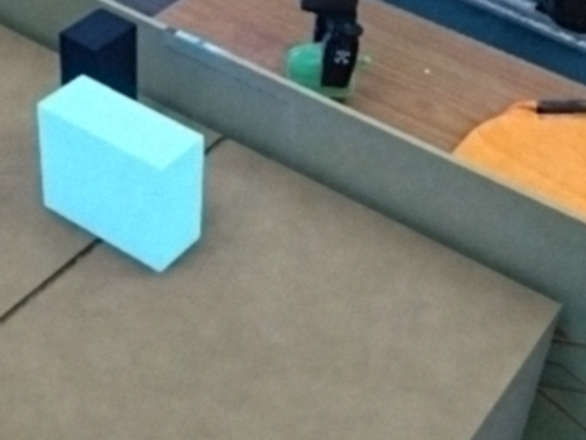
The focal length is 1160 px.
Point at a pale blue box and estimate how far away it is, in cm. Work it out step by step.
Position in the image: (129, 197)
Opposite edges: (39, 130), (200, 213)
Size in the image = √((200 − 39)² + (213 − 130)²) = 181 px
Real size ≈ 10.9 cm
Depth = focal length × real size / size in the image = 1160 × 10.9 / 181 = 69.9 cm
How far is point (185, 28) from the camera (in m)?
1.073
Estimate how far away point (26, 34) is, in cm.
89.0
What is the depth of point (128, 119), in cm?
67.6
